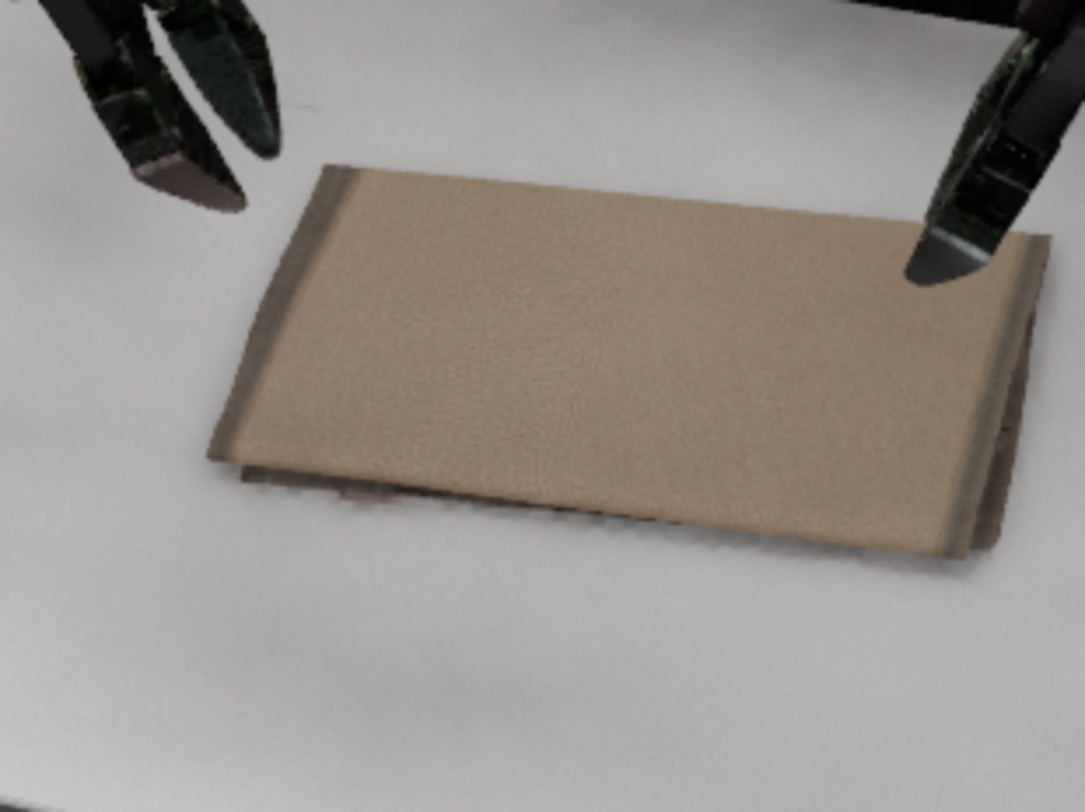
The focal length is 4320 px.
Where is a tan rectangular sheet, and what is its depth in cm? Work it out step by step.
Location: (428, 281)
Edges: (252, 322), (1024, 399)
Size in the image = √((1024 - 252)² + (399 - 322)²) = 776 px
Real size ≈ 34.6 cm
Depth = focal length × real size / size in the image = 4320 × 34.6 / 776 = 192.6 cm
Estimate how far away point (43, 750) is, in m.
1.790
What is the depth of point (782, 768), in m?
1.746
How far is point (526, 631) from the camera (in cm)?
181.2
